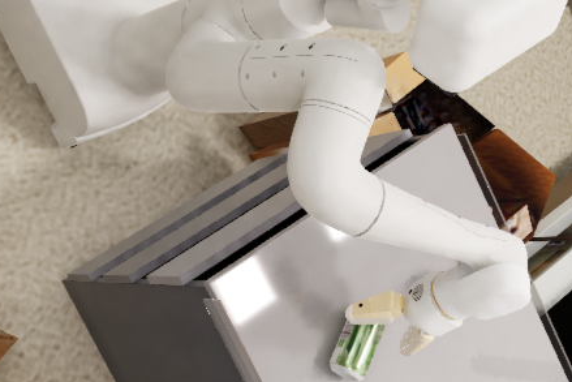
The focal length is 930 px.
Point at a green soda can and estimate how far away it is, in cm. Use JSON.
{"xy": [351, 347], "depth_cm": 158.5}
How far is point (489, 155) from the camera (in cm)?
238.2
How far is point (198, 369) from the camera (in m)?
1.778
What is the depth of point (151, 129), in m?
2.455
